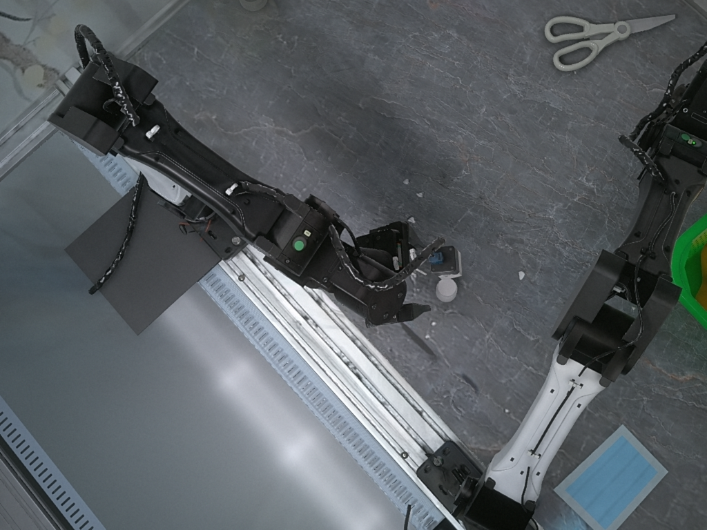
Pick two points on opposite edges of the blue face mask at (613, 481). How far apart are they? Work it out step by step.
Real size: about 13.1 cm
Endpoints: (578, 515), (647, 450)
Size in pixels = sqrt((647 - 578)^2 + (515 - 450)^2) = 95 px
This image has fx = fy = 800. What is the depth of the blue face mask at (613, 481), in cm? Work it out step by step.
Distance = focal length * real size / size in pixels = 800 * 13.1 / 95 = 110.3 cm
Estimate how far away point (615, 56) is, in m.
1.213
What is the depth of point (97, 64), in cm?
82.8
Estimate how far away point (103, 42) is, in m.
1.297
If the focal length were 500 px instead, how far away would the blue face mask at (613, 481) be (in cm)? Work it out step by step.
Distance = focal length * real size / size in pixels = 500 * 13.1 / 95 = 68.9 cm
